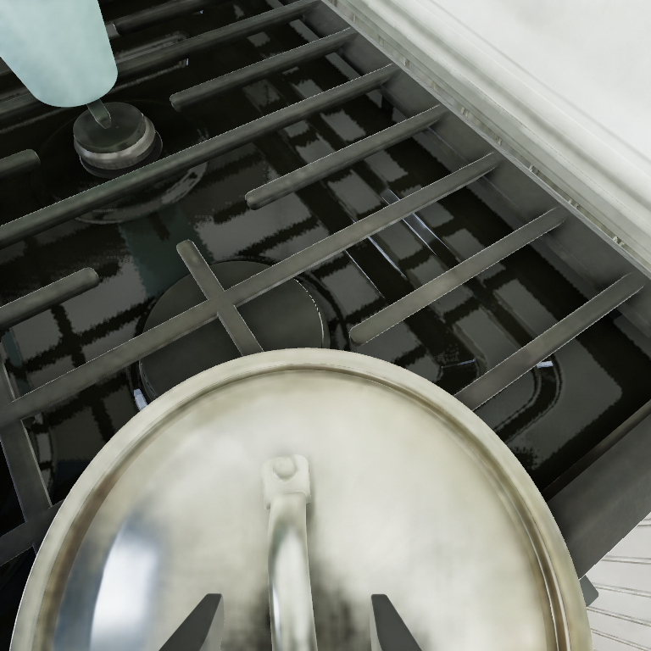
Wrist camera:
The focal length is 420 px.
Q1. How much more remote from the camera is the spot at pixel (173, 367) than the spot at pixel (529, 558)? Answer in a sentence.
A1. Measured from the camera, the spot at pixel (173, 367) sits behind the spot at pixel (529, 558) by 2.7 inches.

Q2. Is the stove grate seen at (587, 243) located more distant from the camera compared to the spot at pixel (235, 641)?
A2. Yes.

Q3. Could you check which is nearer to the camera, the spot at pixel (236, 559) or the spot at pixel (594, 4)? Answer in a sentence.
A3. Measured from the camera, the closer of the spot at pixel (236, 559) and the spot at pixel (594, 4) is the spot at pixel (236, 559).

